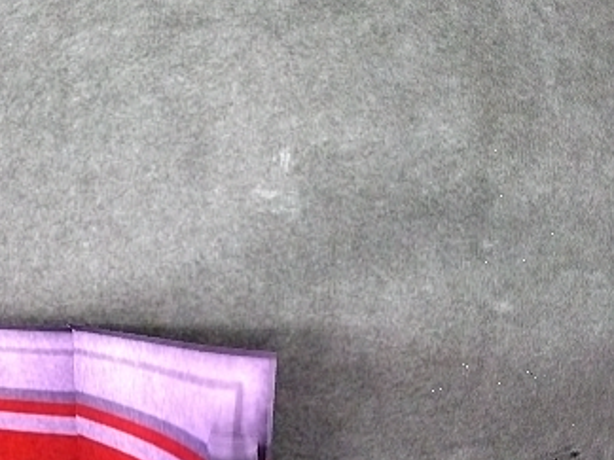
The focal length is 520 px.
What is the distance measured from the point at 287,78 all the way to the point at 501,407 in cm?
14.4

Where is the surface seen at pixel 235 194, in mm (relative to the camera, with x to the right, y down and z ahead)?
(-23, -12, 164)

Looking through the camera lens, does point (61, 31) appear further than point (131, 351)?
Yes

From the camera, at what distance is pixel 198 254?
161 millimetres

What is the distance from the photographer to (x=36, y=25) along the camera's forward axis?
0.15m

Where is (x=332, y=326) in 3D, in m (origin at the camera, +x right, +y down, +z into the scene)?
(0.009, 0.032, 0.169)

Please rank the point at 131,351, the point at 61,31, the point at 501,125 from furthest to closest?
the point at 501,125 > the point at 61,31 > the point at 131,351

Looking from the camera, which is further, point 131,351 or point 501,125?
point 501,125

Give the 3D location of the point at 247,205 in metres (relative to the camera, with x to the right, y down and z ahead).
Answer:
(-0.019, -0.008, 0.165)

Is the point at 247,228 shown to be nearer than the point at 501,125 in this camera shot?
Yes

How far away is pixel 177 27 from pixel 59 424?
0.14 metres

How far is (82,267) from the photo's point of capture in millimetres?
152

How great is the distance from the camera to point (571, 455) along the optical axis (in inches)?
7.42

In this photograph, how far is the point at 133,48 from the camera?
160mm

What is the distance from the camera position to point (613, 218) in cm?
19.8

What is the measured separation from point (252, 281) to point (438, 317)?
67 millimetres

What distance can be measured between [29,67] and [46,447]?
129 millimetres

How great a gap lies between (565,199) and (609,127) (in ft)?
0.15

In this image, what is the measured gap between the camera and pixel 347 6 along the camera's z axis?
177 millimetres

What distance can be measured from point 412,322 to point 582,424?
99 millimetres

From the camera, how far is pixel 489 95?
187 mm

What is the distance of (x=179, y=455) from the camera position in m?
0.11

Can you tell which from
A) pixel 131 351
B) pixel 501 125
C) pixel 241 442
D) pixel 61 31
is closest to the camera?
pixel 241 442
